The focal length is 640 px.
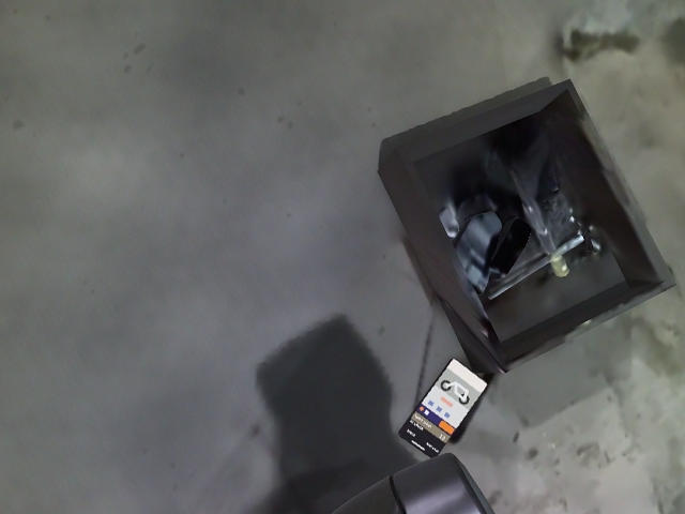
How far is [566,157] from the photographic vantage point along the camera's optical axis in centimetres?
100.6

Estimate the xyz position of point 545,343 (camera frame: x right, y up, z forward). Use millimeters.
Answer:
(272, -115, 862)

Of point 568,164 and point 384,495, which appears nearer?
point 384,495

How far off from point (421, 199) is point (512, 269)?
0.659ft

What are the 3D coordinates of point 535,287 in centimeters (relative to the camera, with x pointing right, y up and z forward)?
(29.0, -4.6, 96.5)

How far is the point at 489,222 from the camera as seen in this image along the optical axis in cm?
93.8

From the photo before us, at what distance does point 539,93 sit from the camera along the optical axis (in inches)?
36.57

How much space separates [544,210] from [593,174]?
0.088 meters

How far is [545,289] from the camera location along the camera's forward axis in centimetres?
96.7

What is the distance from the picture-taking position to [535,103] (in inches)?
37.13

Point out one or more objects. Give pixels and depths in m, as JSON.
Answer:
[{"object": "thin metal rod", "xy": [552, 256], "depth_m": 0.955}, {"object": "smartphone", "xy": [431, 427], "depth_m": 0.914}]

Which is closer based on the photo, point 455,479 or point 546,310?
point 455,479

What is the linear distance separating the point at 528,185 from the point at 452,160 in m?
0.127

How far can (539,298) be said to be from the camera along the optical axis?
96.3 centimetres

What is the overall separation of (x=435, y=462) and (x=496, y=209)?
59.7cm

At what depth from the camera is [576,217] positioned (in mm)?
999

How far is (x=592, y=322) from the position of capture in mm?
880

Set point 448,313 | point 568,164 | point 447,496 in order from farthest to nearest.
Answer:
point 568,164 > point 448,313 > point 447,496
